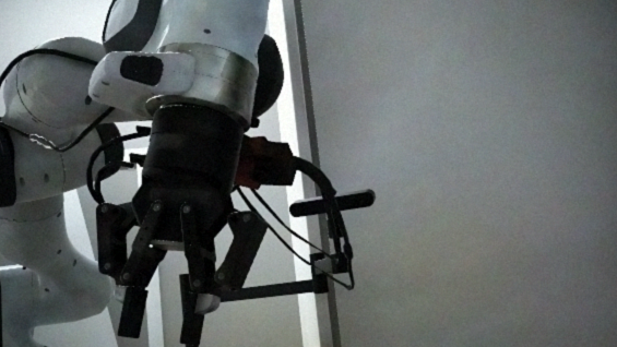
**Could you tell me how far apart the spot at pixel 548,193 and the spot at pixel 434,180 really are? [feet]**
1.2

**Give the depth of the spot at pixel 595,232 relative to the camera. [feet]**
6.6

**Need the closer of the spot at pixel 434,180 and the spot at pixel 55,60 to the camera.**
spot at pixel 55,60

**Is the separation between the spot at pixel 548,193 and the camera under 10 ft?**
Yes.

**Determine the distance from the spot at pixel 312,63 to the spot at pixel 55,60. [feet]**
4.4

**Tell me the distance from the viewpoint to the spot at pixel 605,158. [feet]**
6.7

**Could you estimate how far the spot at pixel 312,63 is from the camera? [feet]**
6.7

**Distance of the spot at pixel 367,46 from the lens? [feet]**
6.8

